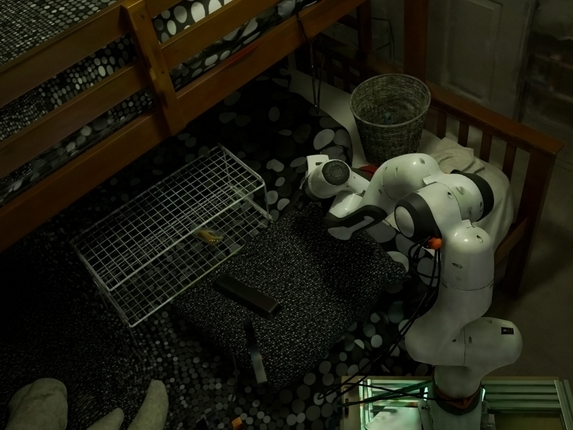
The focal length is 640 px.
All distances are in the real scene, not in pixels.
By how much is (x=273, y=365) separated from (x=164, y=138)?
67.7 centimetres

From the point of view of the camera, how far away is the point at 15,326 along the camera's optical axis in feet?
6.84

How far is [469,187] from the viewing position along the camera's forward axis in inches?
52.18

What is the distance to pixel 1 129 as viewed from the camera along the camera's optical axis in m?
1.36

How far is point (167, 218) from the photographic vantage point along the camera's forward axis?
7.645 ft

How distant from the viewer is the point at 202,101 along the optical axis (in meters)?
1.69

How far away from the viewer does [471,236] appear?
1.28 m

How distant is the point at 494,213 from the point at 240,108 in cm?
110.6

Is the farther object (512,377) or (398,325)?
(398,325)

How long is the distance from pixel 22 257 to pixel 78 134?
98.5cm

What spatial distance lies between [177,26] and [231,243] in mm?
880

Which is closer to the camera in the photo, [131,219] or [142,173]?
[131,219]

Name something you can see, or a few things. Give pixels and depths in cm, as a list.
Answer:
- small clear plastic packet [206,232]: 199.2 cm
- black clothes hanger [313,80]: 179.7 cm
- wicker basket [372,130]: 217.1 cm
- white wire shelf rack [252,204]: 210.9 cm

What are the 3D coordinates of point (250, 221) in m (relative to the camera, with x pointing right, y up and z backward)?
(-0.131, -0.023, -2.315)

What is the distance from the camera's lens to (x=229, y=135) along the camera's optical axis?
2571mm

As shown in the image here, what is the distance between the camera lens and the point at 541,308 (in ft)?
9.09

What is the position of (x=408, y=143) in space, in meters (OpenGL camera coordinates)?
(0.425, 0.249, -2.229)

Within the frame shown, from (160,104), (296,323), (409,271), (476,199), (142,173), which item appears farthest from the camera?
(142,173)
